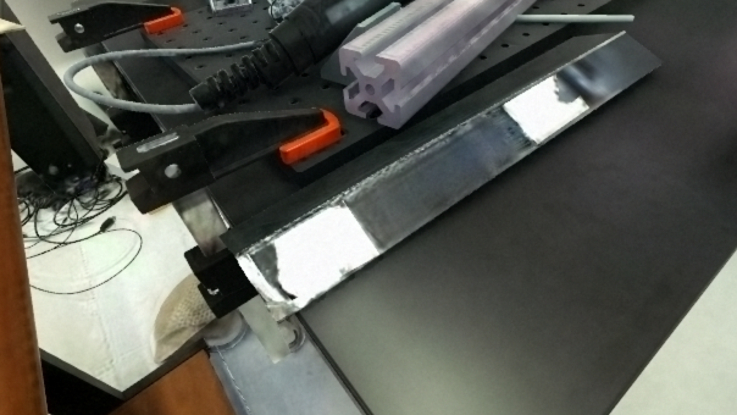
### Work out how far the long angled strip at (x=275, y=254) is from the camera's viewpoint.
150 millimetres

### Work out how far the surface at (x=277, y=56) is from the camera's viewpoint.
228 millimetres

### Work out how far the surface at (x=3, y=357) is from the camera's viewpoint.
109 millimetres

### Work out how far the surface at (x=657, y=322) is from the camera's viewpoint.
135 millimetres

